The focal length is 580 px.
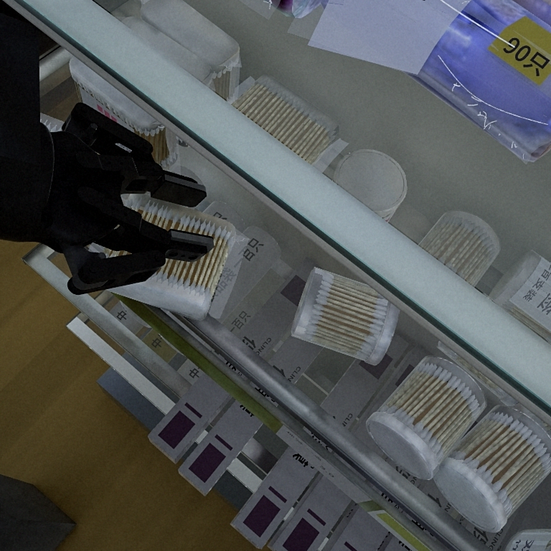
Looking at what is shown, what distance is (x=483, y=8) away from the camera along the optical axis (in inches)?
8.05

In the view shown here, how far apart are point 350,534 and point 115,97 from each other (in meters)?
0.504

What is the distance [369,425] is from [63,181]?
0.894 feet

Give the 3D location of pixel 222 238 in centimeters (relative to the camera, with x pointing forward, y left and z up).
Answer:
(46.3, 4.2, 2.9)

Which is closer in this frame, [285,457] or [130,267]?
[130,267]

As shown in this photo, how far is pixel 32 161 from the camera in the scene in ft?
0.895

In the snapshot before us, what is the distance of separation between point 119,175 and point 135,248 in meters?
0.050

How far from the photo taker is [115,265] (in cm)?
35.7

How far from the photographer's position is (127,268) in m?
0.361

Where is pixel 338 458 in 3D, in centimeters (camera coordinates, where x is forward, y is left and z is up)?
(66.6, -7.3, -21.0)

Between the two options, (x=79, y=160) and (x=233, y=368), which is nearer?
(x=79, y=160)

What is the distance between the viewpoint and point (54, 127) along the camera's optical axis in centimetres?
48.2

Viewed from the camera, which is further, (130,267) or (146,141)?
(146,141)

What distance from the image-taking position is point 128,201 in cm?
46.9

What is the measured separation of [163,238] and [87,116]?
0.098m

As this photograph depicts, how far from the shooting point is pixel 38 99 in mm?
291

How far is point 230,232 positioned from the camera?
46.8cm

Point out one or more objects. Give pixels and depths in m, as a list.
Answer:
- box (296, 471): 0.654 m
- round swab tub (481, 486): 0.389 m
